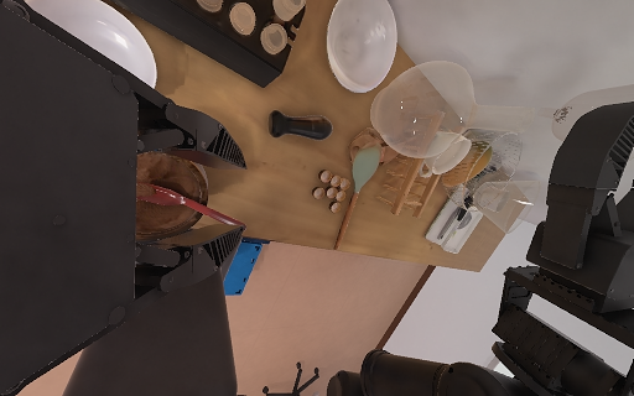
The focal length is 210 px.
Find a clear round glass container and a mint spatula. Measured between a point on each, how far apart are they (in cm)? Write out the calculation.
Clear round glass container: at (447, 109), depth ≈ 34.4 cm
Mint spatula: at (362, 159), depth ≈ 52.1 cm
Difference in the image plane ≈ 11.4 cm
Depth difference = 52.1 − 34.4 = 17.7 cm
Total distance = √(difference in the image plane² + depth difference²) = √(11.4² + 17.7²) = 21.1 cm
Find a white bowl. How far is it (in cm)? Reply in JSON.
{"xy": [348, 55], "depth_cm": 40.9}
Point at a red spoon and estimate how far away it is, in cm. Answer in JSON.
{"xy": [173, 197], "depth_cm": 29.8}
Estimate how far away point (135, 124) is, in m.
0.069
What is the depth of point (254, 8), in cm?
25.7
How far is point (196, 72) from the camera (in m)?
0.319
